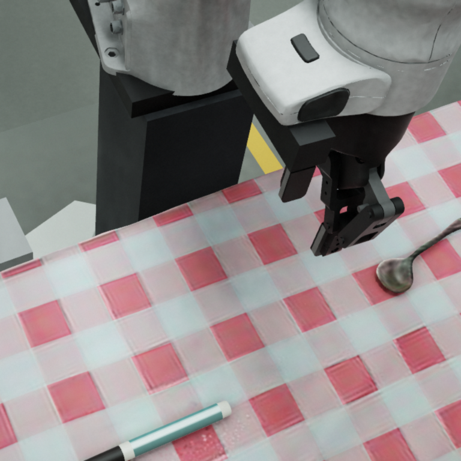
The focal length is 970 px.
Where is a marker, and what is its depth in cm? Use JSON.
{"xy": [134, 445], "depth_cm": 84.2}
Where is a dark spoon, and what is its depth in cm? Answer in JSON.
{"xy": [391, 278], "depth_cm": 98.9}
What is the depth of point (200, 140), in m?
1.145
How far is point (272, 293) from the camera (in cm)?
96.3
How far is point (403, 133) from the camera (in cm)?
63.5
